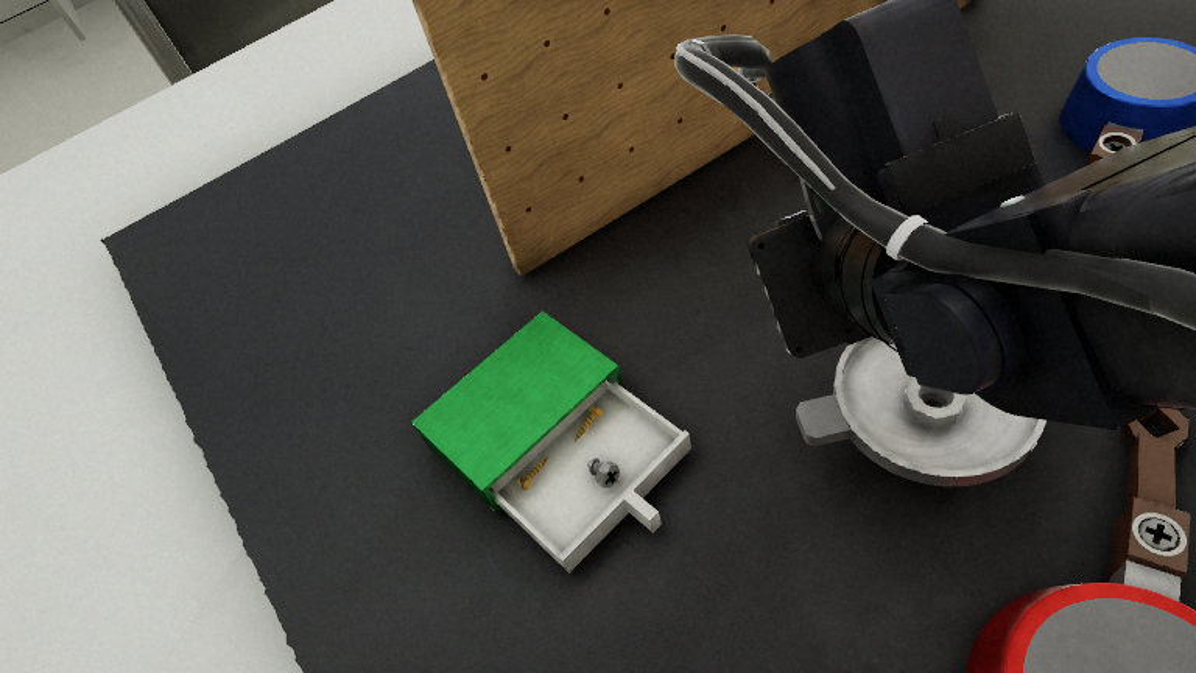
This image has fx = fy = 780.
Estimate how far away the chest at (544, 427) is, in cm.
55.2
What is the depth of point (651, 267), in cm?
63.3
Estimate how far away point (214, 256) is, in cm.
74.2
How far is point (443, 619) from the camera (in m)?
0.481
